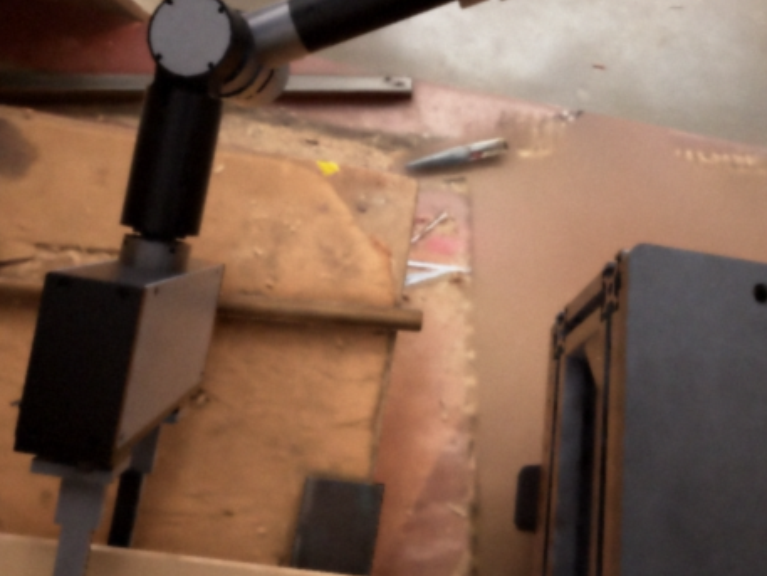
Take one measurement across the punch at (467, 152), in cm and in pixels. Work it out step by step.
Physical size ≈ 10.9 cm
Endpoints: (404, 166), (506, 144)
Size in pixels = √((506 − 404)² + (166 − 144)²) = 104 px
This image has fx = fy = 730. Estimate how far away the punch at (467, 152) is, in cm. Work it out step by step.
Depth = focal length × physical size ÷ size in pixels = 730 × 10.9 ÷ 104 = 76.5 cm
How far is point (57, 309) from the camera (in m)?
0.33
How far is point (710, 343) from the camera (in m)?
0.30
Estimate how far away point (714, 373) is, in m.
0.30
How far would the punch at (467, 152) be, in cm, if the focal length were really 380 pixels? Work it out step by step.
Depth = focal length × physical size ÷ size in pixels = 380 × 10.9 ÷ 104 = 39.8 cm
